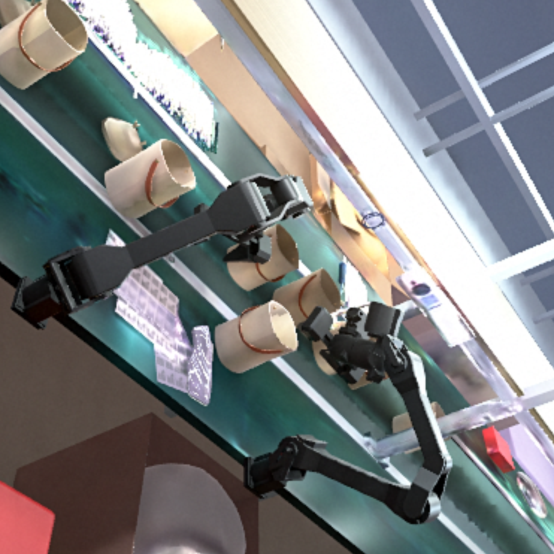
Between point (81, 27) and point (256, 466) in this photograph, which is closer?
point (81, 27)

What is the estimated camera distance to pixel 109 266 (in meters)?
1.211

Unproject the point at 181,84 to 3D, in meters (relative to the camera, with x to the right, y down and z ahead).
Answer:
(-0.249, -0.501, 2.061)

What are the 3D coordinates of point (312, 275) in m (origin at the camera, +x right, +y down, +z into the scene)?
(0.090, -0.005, 2.034)

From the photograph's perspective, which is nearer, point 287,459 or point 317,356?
point 287,459

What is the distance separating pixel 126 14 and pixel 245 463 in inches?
43.32

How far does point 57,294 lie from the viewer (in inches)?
47.41

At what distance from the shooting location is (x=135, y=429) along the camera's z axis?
6.399ft

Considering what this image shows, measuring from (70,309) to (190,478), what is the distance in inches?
33.55

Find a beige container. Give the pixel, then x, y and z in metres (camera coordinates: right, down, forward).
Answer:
(162,173), at (-0.219, -0.197, 1.522)

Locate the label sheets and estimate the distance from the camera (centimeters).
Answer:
(160, 300), 158.0 centimeters

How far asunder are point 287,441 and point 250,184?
567 mm

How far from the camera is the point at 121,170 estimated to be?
1564 mm

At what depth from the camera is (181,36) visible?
2147mm

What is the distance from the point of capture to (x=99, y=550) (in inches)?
69.72

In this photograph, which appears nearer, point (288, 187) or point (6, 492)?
point (288, 187)

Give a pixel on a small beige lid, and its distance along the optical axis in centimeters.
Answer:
[117, 132], 165.4 centimeters

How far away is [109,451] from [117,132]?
2.558ft

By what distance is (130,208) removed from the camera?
1573mm

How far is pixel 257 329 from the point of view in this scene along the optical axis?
166.6 centimetres
